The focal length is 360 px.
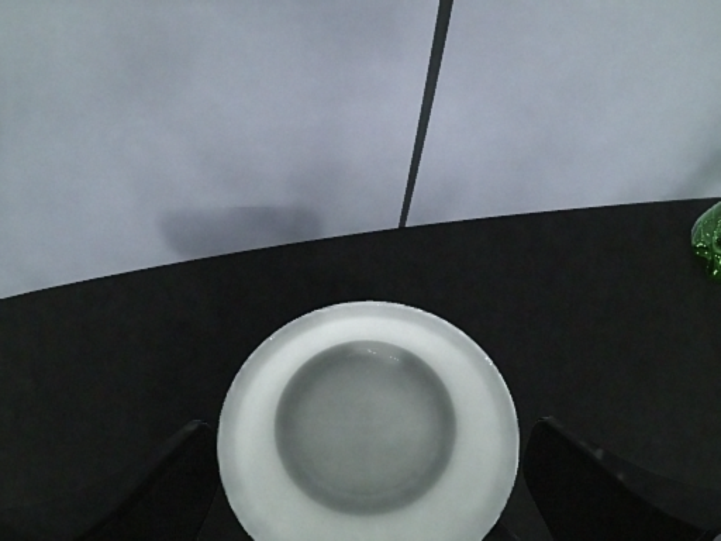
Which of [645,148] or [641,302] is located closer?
[645,148]

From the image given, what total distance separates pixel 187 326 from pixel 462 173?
0.542 feet

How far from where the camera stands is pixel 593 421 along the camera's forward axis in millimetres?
165

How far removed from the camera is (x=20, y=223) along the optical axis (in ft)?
0.40

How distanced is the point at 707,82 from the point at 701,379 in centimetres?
19.8

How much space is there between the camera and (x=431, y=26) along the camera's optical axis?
0.280 feet

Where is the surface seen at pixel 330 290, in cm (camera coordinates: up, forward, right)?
(-1.1, 19.3, -1.6)

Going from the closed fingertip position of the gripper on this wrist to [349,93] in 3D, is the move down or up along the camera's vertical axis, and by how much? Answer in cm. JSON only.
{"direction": "up", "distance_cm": 11.2}

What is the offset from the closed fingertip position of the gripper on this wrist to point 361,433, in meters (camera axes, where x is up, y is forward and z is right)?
(-0.024, 0.064, -0.004)

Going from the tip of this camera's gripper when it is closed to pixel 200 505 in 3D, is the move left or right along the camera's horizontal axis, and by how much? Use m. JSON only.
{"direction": "left", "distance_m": 0.050}

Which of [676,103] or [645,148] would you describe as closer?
[676,103]

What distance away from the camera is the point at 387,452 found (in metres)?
0.16

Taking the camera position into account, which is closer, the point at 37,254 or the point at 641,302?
the point at 37,254

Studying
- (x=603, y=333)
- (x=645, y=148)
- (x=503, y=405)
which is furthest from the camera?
(x=603, y=333)

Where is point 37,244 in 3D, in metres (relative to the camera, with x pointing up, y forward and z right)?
(0.014, 0.143, -0.177)

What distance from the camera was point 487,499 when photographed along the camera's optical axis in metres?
0.09

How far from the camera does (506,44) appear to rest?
92mm

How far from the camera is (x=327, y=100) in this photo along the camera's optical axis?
4.29 inches

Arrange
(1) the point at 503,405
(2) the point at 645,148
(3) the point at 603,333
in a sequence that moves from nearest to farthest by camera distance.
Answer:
(1) the point at 503,405, (2) the point at 645,148, (3) the point at 603,333

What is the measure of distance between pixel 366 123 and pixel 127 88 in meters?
0.08

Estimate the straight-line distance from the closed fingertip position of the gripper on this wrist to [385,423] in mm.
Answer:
69

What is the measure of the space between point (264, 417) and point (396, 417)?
65mm

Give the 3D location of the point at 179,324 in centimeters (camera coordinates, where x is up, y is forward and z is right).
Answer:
(-3.1, 18.6, -10.2)

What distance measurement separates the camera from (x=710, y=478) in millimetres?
141

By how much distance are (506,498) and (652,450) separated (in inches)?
6.76

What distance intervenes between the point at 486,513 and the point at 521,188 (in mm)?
159

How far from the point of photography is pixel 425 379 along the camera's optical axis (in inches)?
6.67
